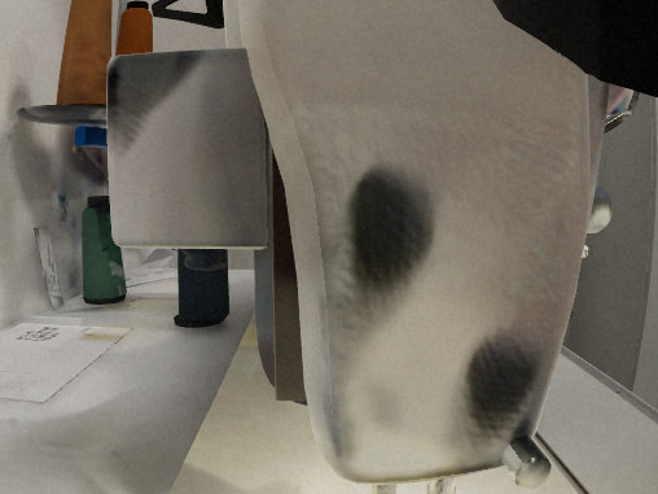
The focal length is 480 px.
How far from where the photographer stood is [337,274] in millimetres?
76

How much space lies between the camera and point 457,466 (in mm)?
82

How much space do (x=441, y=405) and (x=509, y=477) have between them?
5.62 inches

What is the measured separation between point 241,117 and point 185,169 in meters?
0.014

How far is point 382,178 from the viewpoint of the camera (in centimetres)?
7.5

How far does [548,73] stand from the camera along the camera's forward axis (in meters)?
0.075

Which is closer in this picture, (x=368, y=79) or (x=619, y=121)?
(x=368, y=79)

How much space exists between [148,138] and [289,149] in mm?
28

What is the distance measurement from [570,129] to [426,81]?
0.089 feet

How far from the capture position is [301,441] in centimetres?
22.6

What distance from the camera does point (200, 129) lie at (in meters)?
0.083

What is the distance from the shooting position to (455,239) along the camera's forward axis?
7.8 cm

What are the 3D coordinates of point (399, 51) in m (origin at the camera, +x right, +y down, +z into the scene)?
(0.011, -0.032, 0.074)

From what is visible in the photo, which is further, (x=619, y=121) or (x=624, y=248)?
(x=624, y=248)

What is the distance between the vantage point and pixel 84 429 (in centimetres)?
22.3

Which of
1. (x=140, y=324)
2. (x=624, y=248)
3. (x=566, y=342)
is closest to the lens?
(x=140, y=324)

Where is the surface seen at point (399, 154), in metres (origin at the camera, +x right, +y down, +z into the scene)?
(0.011, -0.014, 0.075)
